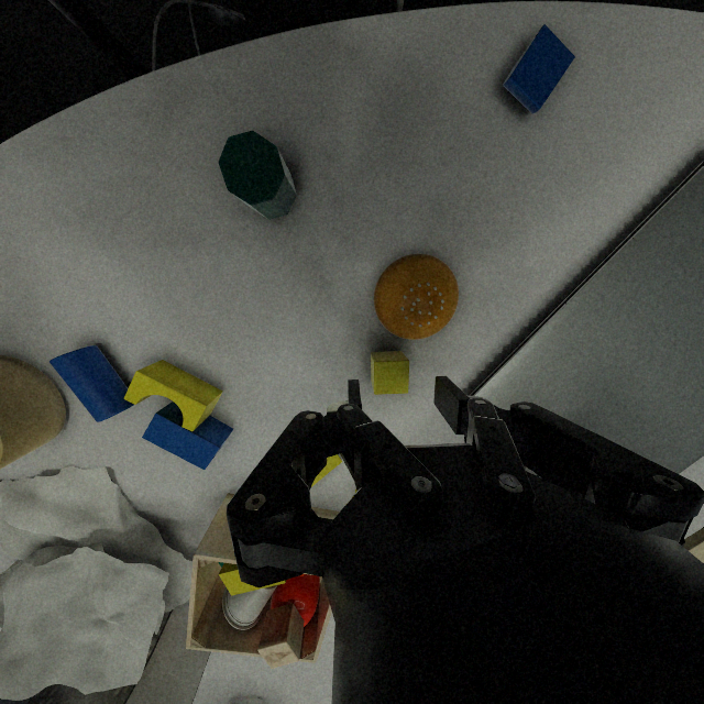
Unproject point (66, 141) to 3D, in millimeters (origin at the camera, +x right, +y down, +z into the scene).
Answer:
(-208, -154, 178)

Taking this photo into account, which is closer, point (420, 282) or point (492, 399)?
point (420, 282)

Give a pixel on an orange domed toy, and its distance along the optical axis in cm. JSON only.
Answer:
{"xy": [418, 285], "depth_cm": 19.1}

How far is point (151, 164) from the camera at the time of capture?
183 millimetres

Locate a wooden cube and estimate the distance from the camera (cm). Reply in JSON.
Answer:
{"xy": [285, 638], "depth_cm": 22.3}

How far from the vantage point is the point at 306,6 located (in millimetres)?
281

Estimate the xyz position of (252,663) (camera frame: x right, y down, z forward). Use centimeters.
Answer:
(-14.4, 45.0, 35.3)

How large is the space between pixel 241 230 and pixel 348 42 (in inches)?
5.74

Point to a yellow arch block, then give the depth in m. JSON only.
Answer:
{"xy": [149, 383], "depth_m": 0.199}

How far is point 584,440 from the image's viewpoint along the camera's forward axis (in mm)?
92

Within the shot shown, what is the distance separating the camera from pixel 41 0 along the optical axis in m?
0.66

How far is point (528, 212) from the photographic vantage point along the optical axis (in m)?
0.20

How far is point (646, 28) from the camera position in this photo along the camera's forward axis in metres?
0.17

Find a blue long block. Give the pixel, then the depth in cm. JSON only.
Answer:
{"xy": [205, 440], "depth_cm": 21.5}

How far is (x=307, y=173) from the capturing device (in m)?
0.19

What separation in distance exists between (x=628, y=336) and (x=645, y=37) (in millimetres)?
209

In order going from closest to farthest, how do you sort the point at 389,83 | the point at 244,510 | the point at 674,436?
the point at 244,510 → the point at 389,83 → the point at 674,436

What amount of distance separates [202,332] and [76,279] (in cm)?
10.7

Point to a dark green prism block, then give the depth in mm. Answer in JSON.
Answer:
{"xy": [251, 166], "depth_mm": 151}

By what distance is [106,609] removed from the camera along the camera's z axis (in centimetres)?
22.4

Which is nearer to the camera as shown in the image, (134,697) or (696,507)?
(696,507)

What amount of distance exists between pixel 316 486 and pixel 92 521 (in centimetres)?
23.1

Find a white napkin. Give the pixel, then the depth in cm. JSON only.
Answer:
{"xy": [81, 618], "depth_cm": 22.9}
